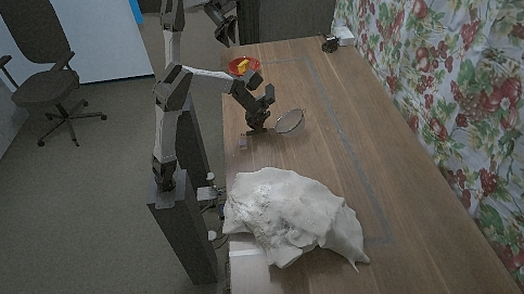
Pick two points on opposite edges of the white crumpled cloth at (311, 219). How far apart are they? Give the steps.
Physical span ≈ 41.2 cm
Endpoints: (224, 215), (360, 222)
Span in pixels = √((360 − 224)² + (222 − 215)²) = 136 px
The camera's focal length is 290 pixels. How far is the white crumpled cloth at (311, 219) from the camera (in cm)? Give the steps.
Depth = focal length × physical span / span in pixels = 290 × 41.2 / 136 = 87.9 cm
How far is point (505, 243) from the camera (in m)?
0.791
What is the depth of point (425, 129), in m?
1.060
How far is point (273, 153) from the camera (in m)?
1.141
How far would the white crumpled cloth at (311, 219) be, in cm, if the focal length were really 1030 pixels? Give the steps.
Depth = focal length × physical span / span in pixels = 1030 × 41.2 / 136 = 312.0 cm
